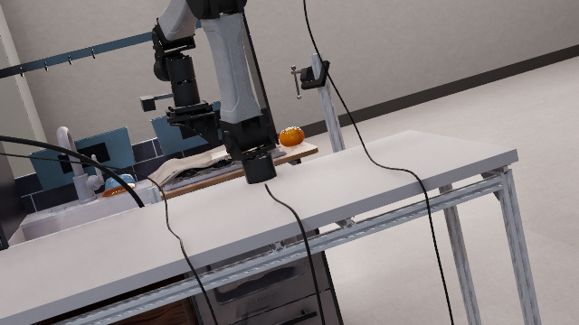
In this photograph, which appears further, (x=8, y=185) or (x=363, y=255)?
(x=363, y=255)

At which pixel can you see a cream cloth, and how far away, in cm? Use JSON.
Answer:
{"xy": [213, 154], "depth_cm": 153.1}

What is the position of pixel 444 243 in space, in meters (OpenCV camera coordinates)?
(0.527, 0.275, 2.122)

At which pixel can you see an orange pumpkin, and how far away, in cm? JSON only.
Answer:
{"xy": [289, 134], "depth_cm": 157.8}

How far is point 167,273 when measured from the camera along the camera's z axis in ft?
2.75

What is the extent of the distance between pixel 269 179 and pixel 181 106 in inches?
11.94

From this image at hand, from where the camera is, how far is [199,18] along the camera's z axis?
44.78 inches

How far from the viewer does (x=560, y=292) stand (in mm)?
1602

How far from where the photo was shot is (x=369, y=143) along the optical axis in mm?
1271

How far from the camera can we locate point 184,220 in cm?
104.4

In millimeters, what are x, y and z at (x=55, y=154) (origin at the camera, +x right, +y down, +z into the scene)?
(-592, -19, 1580)

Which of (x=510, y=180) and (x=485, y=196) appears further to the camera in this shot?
(x=485, y=196)

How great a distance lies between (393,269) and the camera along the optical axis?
2017mm

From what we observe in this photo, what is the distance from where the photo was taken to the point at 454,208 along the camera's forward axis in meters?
1.19

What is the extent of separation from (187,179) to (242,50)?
0.43 metres

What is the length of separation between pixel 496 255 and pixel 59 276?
140.4cm

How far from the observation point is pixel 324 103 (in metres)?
1.29

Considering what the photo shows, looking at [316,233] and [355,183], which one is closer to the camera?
[355,183]

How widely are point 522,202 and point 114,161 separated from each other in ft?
4.90
